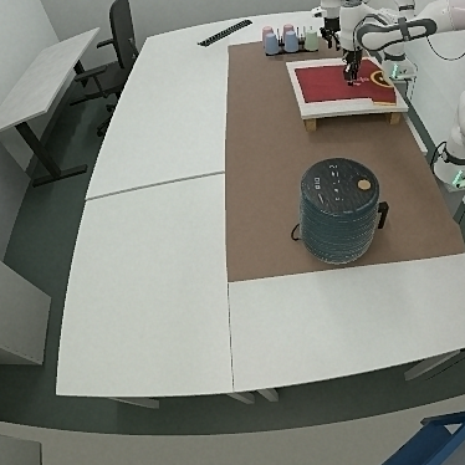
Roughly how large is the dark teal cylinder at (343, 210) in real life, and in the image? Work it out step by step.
Actual span ~ 30.8 cm
Opposite edges: (343, 158), (343, 263)
Span in pixels = 263 - 158 = 105 px
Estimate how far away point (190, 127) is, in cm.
143.4
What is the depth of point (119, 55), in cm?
199.7
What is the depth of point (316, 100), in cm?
130.5
